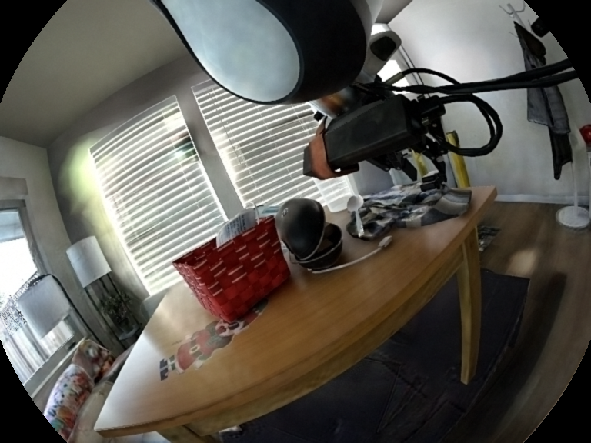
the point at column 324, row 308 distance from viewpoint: 19 cm
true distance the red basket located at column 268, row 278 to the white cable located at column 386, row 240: 16 cm
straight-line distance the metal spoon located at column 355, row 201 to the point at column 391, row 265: 24 cm
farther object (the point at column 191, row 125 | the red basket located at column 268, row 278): the point at column 191, row 125
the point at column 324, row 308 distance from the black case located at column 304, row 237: 8 cm
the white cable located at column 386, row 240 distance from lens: 25 cm
